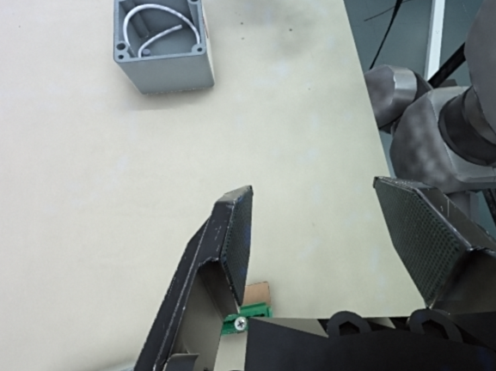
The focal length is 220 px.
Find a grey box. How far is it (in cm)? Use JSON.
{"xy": [186, 64], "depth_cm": 19.2}
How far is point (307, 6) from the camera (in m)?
0.257
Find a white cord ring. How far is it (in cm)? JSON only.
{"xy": [157, 6], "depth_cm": 21.0}
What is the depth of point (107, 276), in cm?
17.6
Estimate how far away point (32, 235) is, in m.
0.182
